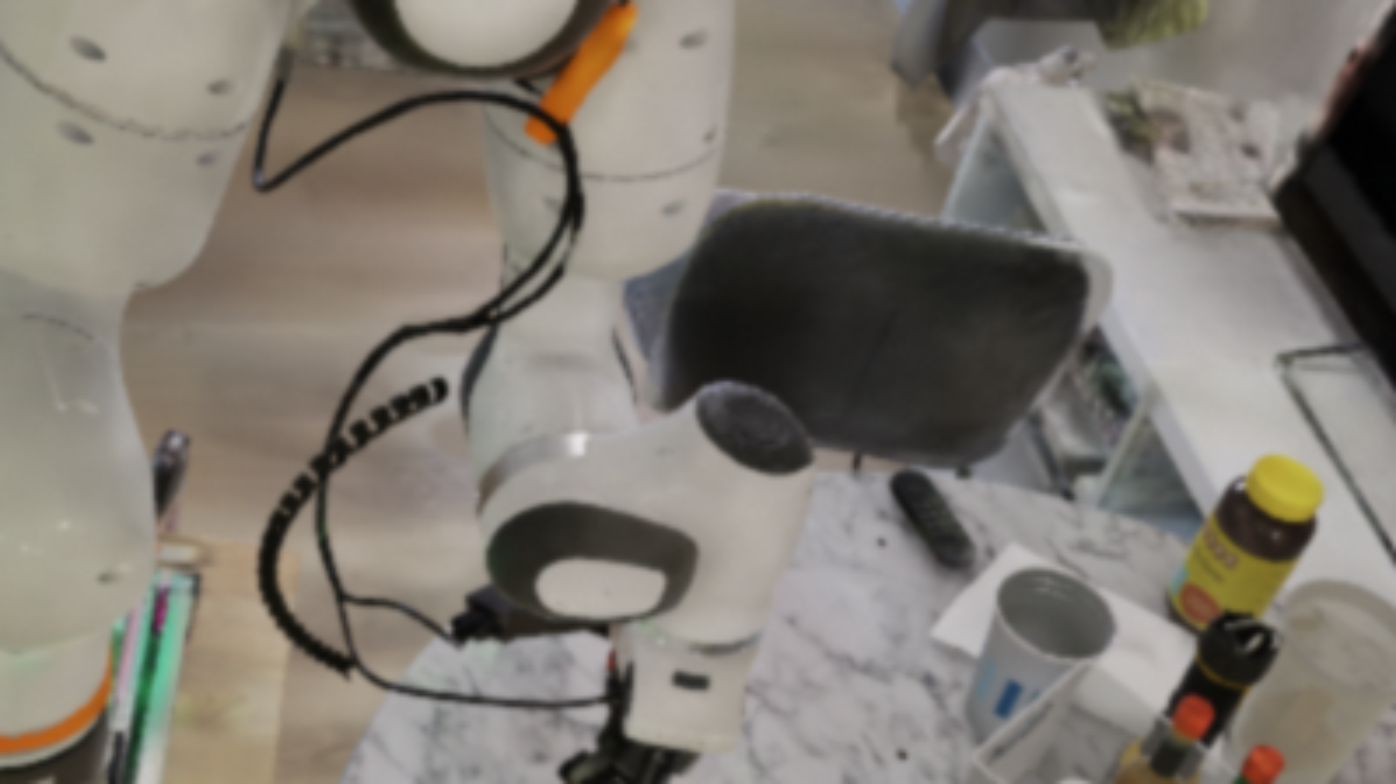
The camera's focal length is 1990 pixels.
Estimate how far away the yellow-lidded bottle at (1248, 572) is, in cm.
159.6
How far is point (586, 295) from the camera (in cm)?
106.2
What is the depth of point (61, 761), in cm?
102.9
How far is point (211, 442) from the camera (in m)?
2.569
